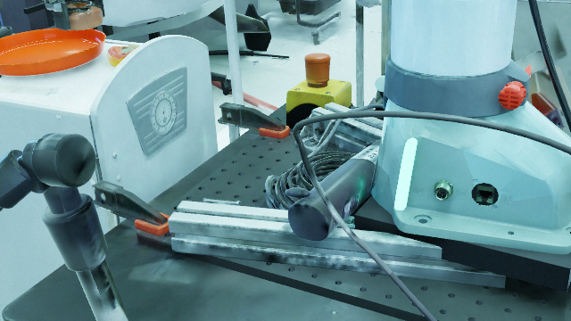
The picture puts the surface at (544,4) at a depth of 82.2 inches.
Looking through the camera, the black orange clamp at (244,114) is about 38.2 inches away.
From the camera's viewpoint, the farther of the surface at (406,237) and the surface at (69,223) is the surface at (406,237).
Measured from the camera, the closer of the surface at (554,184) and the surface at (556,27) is the surface at (554,184).
